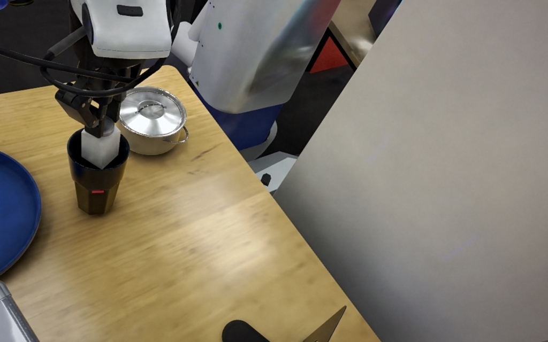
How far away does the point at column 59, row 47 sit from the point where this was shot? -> 354 mm
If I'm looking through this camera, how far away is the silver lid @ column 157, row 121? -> 714 mm
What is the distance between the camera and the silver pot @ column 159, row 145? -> 719 mm
